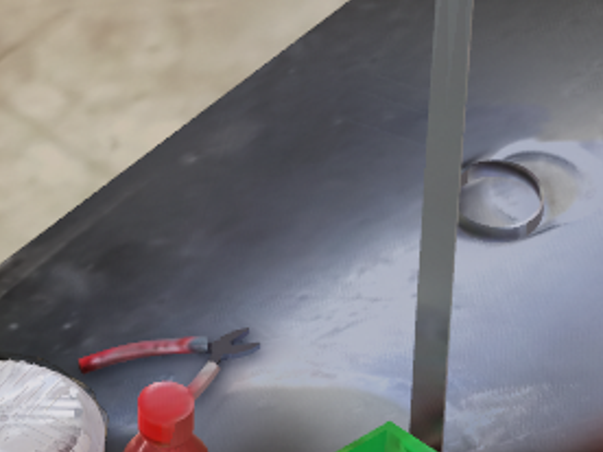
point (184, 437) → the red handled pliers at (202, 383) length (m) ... 0.34
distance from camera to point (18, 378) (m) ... 4.24
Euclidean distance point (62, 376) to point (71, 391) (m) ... 0.05
